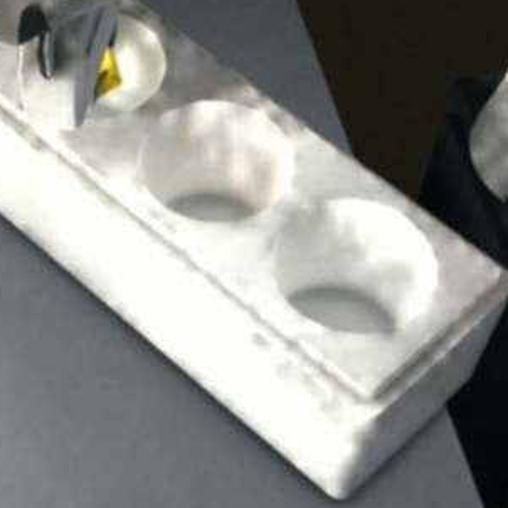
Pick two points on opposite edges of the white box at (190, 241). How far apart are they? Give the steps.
Physical size ≈ 18.6 cm
Endpoints: (124, 319), (297, 117)
Apparent size = √((297 − 124)² + (319 − 117)²) = 266 px
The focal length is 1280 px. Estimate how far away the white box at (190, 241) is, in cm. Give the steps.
Depth = focal length × physical size / apparent size = 1280 × 18.6 / 266 = 89.5 cm
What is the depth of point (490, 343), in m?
1.10
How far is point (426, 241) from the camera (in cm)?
81.7
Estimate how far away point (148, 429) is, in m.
0.89
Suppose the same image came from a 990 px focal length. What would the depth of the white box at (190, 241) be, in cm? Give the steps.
Depth = focal length × physical size / apparent size = 990 × 18.6 / 266 = 69.2 cm
